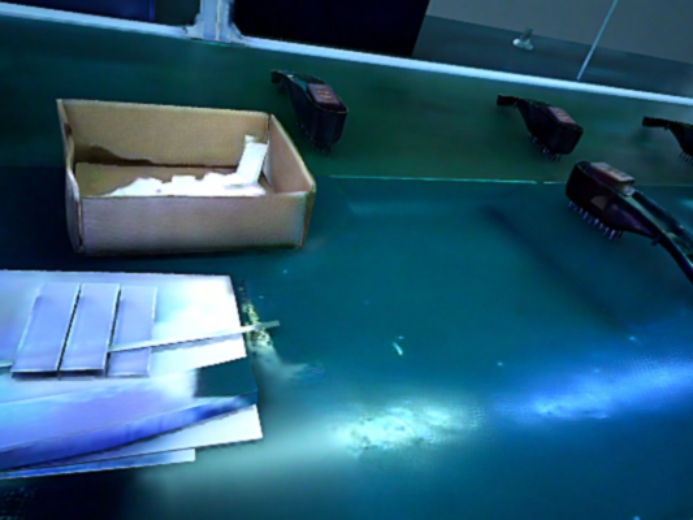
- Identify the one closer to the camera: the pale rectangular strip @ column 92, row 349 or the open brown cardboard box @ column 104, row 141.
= pale rectangular strip
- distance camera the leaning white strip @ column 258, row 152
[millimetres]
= 515
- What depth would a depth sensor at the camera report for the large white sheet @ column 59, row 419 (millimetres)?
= 282
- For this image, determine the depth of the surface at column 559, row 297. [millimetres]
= 481
